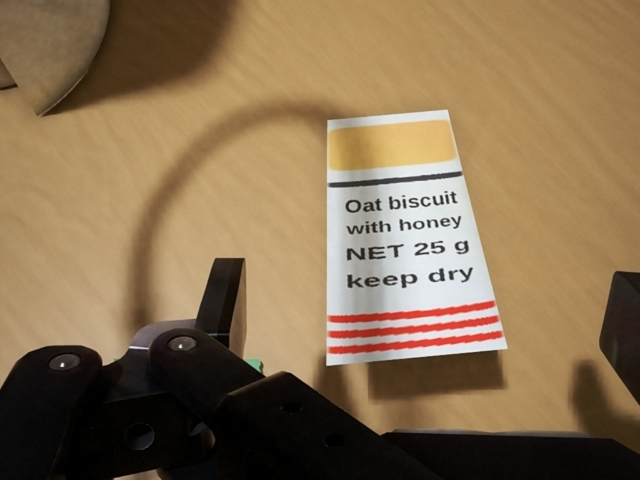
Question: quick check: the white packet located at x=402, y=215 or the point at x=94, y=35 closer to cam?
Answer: the white packet located at x=402, y=215

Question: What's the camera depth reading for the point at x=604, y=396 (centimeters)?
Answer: around 25.6 centimeters

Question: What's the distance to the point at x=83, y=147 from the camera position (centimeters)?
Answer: around 28.7 centimeters

